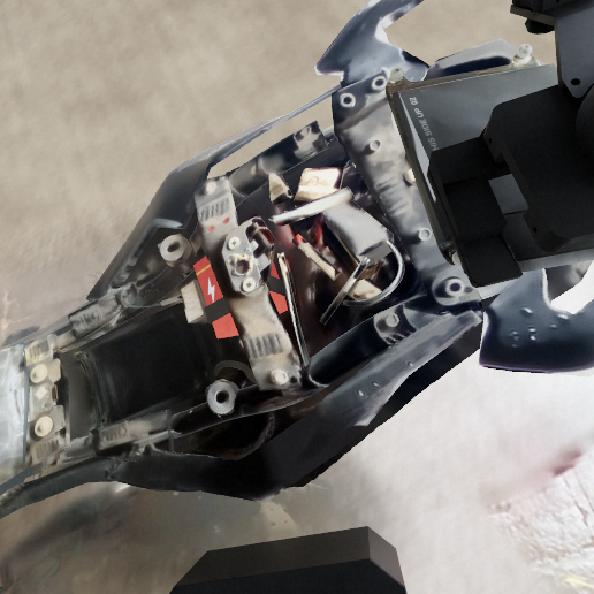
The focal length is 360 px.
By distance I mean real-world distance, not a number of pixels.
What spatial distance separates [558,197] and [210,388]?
345mm

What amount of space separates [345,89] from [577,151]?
0.763 feet

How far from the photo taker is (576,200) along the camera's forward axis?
5.26 inches

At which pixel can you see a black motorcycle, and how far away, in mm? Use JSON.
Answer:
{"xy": [321, 288], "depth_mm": 368}

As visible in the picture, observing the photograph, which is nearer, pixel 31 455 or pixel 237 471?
pixel 237 471

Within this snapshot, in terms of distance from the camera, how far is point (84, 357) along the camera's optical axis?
1.786 feet

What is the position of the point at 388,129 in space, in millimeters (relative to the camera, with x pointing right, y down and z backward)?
(78, -144, -307)

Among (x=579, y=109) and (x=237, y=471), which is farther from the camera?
(x=237, y=471)

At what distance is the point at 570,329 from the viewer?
9.21 inches

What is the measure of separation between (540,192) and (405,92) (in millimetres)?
171

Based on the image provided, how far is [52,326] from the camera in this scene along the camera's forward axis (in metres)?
0.580

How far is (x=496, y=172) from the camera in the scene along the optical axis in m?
0.166

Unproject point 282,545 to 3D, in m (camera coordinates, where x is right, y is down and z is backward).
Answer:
(-0.042, 0.687, -1.018)

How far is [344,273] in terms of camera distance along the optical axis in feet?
1.156

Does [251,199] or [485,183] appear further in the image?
[251,199]

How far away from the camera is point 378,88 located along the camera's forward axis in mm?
312

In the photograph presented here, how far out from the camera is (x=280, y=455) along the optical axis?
34.3cm

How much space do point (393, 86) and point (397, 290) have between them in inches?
6.57
